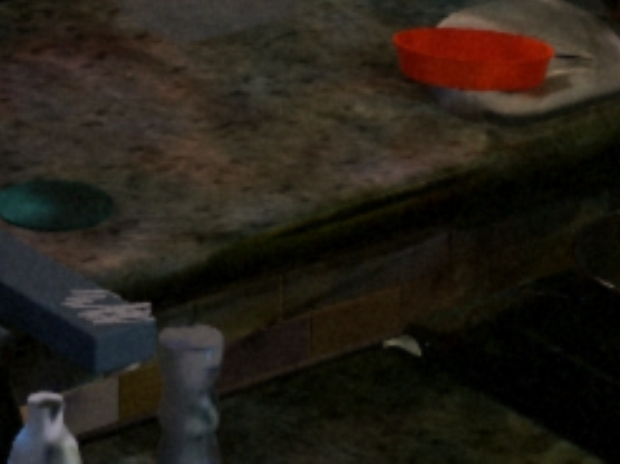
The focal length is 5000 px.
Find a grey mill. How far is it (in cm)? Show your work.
Location: (202, 359)
Edges: (161, 392), (216, 394)
Apparent size = sqrt((216 - 161)^2 + (394 - 392)^2) = 55 px
Physical size: about 4.3 cm
Distance from the camera = focal length * physical size / apparent size = 5000 * 4.3 / 55 = 390.9 cm
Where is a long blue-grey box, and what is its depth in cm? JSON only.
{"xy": [99, 326], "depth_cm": 390.3}
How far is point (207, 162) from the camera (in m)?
4.290
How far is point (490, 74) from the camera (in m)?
4.396
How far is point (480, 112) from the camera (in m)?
4.394
